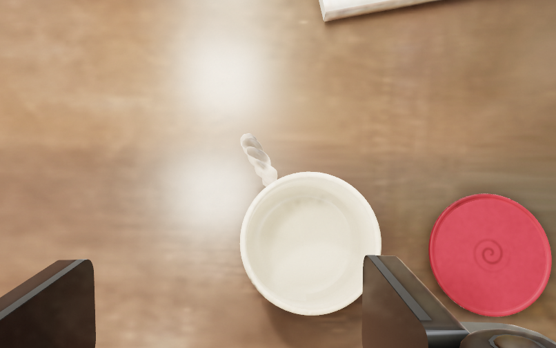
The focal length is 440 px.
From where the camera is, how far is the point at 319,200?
0.330m

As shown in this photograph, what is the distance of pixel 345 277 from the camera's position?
317 mm

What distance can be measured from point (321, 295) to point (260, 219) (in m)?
0.070

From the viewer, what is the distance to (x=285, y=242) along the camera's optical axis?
32.6cm

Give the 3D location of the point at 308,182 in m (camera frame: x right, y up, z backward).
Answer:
(0.021, -0.006, -0.298)

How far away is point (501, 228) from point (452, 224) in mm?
37

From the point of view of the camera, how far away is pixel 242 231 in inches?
9.71

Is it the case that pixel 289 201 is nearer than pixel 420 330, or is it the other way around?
pixel 420 330

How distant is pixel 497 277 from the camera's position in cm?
32.5

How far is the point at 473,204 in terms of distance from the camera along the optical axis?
334 mm

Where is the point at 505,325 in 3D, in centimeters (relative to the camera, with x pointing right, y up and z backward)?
(3.3, -2.2, -6.5)

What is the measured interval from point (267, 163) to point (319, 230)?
0.091 metres

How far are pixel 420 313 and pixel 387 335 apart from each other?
0.052 ft

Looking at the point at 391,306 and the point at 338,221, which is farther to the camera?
the point at 338,221

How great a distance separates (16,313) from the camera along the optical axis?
0.210ft

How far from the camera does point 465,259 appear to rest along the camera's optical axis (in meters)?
0.327
